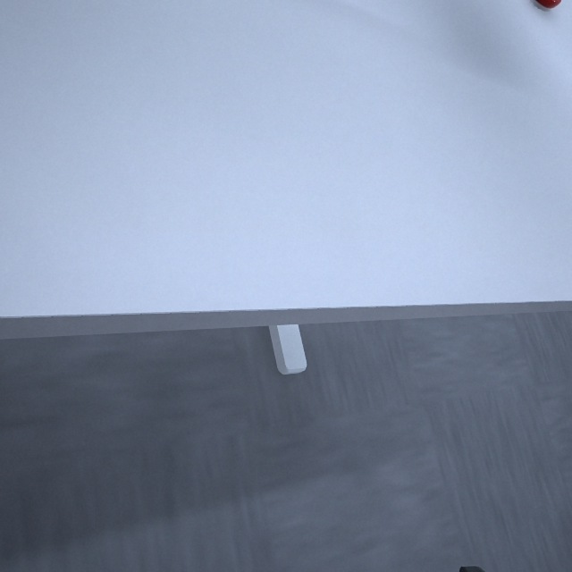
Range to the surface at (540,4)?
583 mm
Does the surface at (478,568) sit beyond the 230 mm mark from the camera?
no
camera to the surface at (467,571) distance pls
95 mm
